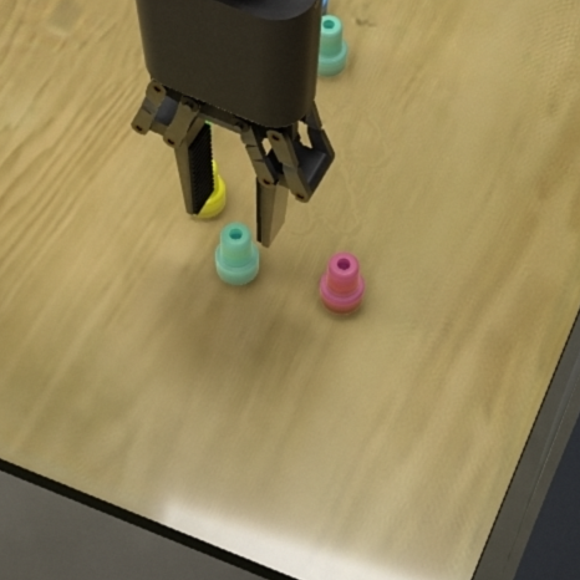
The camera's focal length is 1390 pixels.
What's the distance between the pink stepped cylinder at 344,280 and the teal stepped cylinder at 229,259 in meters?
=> 0.07 m
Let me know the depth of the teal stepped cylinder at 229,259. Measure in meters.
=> 0.82 m
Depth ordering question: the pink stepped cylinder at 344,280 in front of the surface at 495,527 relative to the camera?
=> Yes
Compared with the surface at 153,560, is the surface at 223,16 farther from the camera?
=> No
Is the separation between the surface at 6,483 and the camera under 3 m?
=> Yes
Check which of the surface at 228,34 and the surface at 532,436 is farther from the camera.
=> The surface at 532,436
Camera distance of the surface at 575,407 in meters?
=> 1.62 m
